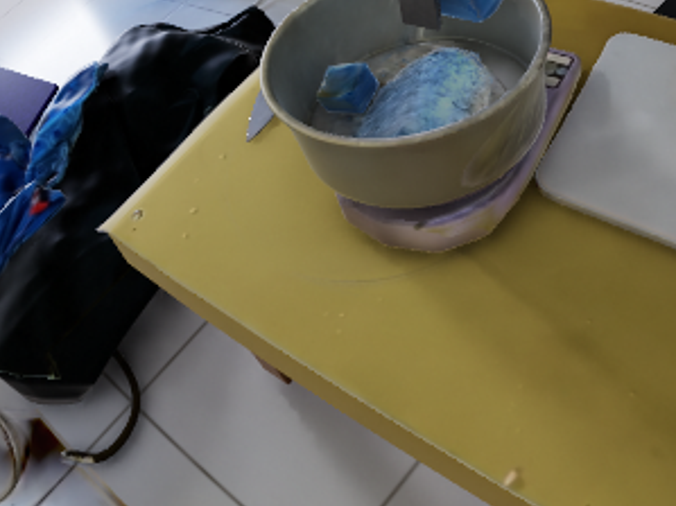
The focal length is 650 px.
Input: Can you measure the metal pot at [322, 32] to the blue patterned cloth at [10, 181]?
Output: 542 mm
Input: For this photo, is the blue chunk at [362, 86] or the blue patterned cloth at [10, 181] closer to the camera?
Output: the blue chunk
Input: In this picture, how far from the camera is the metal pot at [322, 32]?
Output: 476 mm
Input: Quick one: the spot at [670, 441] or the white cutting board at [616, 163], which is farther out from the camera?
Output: the white cutting board at [616, 163]
